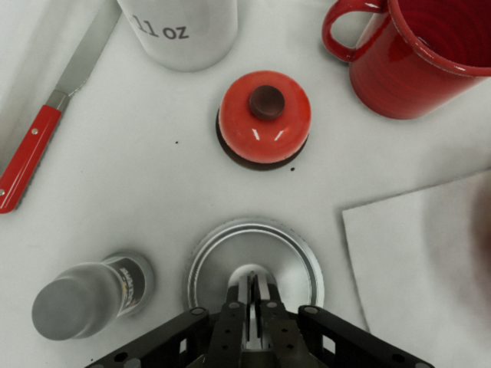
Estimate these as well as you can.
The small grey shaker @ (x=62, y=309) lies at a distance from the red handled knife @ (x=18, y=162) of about 13 cm.
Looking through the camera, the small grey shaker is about 13 cm away.
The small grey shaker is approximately 4 cm in width.
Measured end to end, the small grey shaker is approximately 7 cm.
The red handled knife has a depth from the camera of 20 cm.
